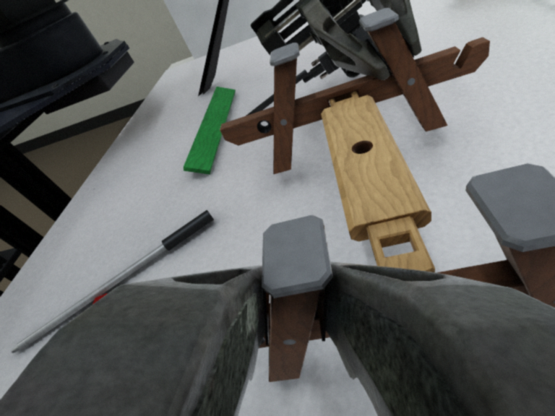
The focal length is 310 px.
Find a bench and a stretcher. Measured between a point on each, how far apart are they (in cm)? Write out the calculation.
Bench: pixel (214, 113), depth ≈ 40.7 cm
Stretcher: pixel (353, 139), depth ≈ 18.4 cm
Difference across the image ≈ 15.1 cm
Depth difference = 40.7 - 18.4 = 22.3 cm
Distance = sqrt(difference across the image^2 + depth difference^2) = sqrt(15.1^2 + 22.3^2) = 26.9 cm
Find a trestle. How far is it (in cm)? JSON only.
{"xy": [416, 84], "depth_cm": 21.6}
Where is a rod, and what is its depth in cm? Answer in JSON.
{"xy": [186, 229], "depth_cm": 26.5}
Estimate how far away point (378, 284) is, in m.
0.07
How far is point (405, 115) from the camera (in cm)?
29.2
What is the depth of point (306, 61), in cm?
45.9
